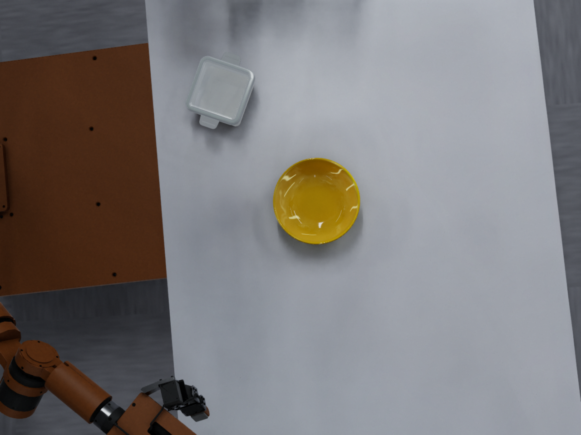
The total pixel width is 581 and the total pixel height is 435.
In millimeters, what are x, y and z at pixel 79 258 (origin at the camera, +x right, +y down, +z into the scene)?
(-512, 99, 1872)

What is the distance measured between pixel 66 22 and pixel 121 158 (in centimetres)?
60.3

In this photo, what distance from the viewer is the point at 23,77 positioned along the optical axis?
6.282 feet

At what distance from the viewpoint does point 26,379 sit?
1147 millimetres

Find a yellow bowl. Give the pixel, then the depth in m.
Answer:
(329,203), 1.370 m

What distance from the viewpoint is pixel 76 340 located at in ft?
7.124

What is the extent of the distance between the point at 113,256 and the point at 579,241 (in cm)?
123.2

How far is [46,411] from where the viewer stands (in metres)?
2.163

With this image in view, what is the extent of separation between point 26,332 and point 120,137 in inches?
27.01

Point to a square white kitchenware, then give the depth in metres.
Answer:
(218, 78), 1.343 metres

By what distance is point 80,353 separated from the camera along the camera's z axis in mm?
2168

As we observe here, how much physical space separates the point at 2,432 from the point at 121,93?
3.381 ft

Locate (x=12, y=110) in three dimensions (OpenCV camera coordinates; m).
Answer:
(-0.687, -0.265, 1.911)

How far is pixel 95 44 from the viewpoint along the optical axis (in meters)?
2.227

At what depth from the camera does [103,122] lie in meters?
1.891

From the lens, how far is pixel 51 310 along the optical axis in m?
2.183

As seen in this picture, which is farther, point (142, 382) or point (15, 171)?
point (142, 382)

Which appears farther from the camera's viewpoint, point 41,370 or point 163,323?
point 163,323

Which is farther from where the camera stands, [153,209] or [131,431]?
[153,209]
